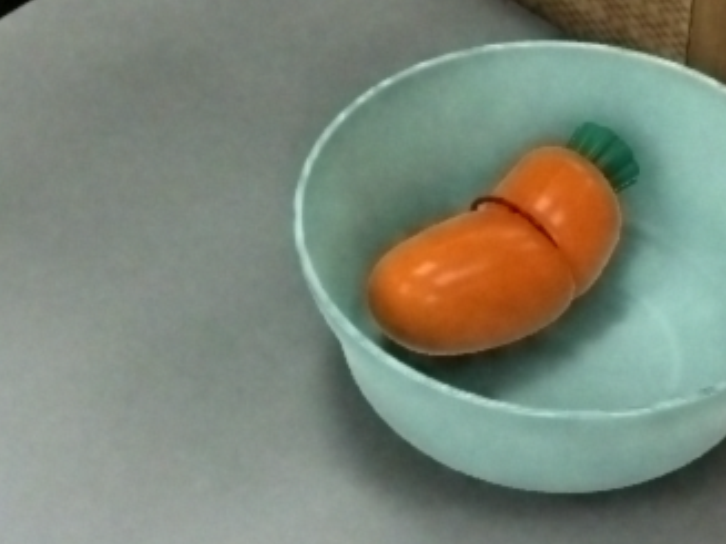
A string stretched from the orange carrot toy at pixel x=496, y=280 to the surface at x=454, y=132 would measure 5 centimeters.
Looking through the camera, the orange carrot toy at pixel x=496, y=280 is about 95 centimeters away.
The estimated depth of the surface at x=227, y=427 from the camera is 96 centimeters.
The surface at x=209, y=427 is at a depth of 96 centimeters.
